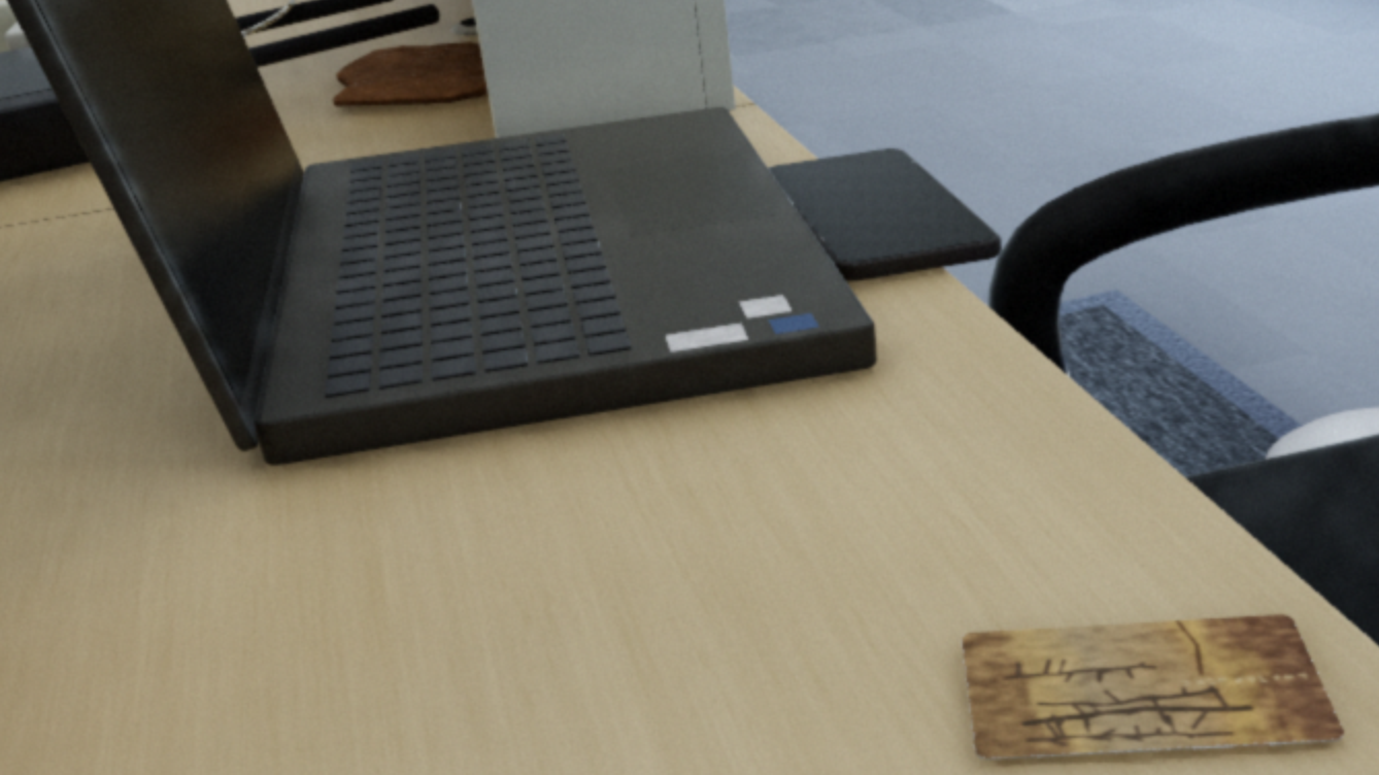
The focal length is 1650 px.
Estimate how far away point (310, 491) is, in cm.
55.0
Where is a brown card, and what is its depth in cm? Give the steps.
Position in the image: (1233, 660)
Edges: (969, 697), (1318, 677)
Apparent size = √((1318 - 969)² + (697 - 677)²) = 350 px
True size ≈ 8.5 cm
Distance from the camera = focal length · true size / apparent size = 1650 · 8.5 / 350 = 40.1 cm
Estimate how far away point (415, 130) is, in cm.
95.0
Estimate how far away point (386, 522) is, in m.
0.53
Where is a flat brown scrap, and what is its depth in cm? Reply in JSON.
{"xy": [460, 77], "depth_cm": 102.0}
